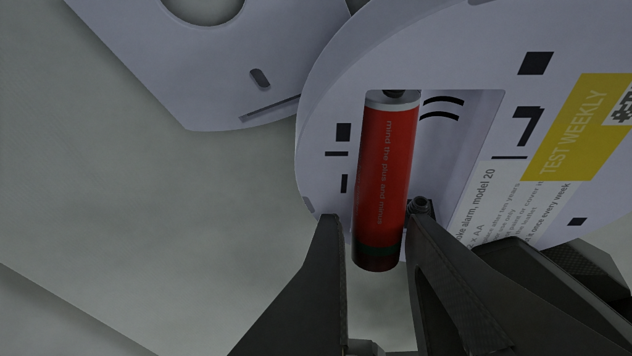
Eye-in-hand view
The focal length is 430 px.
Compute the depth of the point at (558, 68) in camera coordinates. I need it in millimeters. 83mm.
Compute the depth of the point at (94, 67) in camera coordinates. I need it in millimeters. 123mm.
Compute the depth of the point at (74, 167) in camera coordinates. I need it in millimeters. 155mm.
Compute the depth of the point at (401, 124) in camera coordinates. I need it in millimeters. 96mm.
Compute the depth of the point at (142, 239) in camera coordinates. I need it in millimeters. 196mm.
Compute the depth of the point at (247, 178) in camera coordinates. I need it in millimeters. 167mm.
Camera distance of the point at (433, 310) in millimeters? 108mm.
